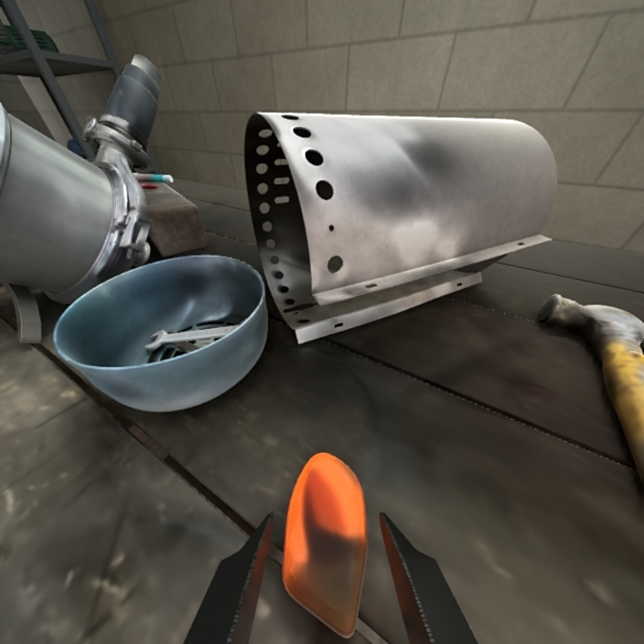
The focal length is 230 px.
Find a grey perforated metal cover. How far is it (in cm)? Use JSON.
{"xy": [380, 217], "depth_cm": 15.6}
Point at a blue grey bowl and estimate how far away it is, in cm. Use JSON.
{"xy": [89, 342], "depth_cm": 17.5}
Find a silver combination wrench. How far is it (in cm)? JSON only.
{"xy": [159, 341], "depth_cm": 21.4}
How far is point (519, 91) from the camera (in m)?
0.793
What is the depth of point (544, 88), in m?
0.765
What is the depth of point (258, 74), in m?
1.151
